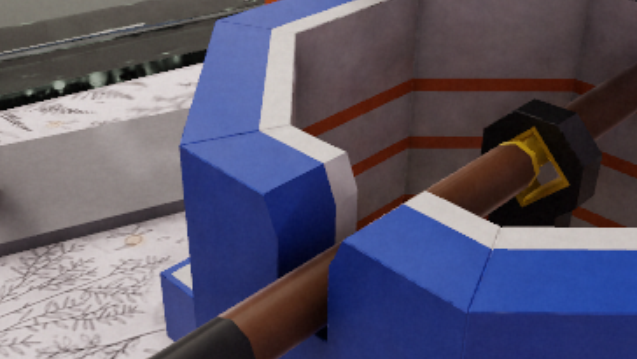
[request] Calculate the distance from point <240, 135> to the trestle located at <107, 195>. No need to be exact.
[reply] About 26 centimeters.
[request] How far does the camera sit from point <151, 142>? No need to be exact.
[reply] About 47 centimeters.
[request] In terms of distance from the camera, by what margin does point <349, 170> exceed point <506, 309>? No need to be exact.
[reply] About 4 centimeters.
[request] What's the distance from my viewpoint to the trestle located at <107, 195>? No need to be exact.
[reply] About 42 centimeters.
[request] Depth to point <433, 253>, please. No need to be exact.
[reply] About 14 centimeters.
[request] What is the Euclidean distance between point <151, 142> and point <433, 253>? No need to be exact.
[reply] About 35 centimeters.
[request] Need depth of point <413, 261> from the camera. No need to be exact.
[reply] About 14 centimeters.
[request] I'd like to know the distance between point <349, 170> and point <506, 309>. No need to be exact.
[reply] About 5 centimeters.
